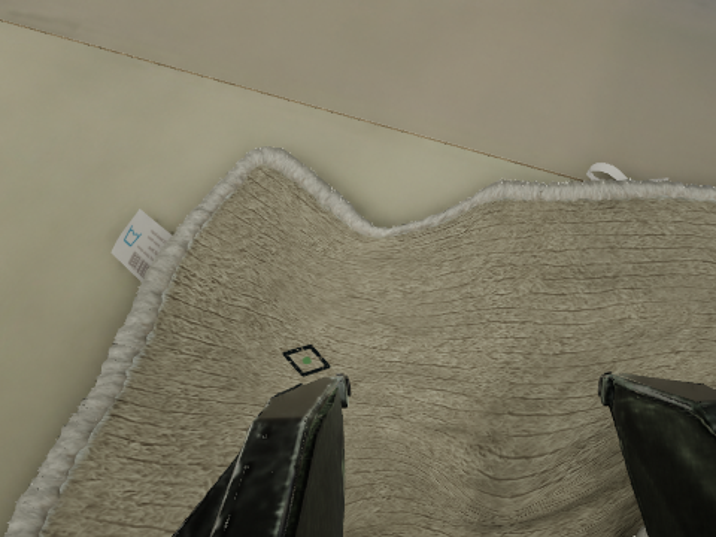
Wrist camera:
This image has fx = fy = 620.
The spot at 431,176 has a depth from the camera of 0.287 m.
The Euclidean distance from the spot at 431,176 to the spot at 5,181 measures 0.192 m.
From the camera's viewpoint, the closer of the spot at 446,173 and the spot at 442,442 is the spot at 442,442.
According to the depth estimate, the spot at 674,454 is 0.073 m from the camera.
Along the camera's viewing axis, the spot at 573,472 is 0.190 m out.
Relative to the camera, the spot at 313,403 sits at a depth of 0.082 m.
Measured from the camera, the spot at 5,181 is 0.290 m away.
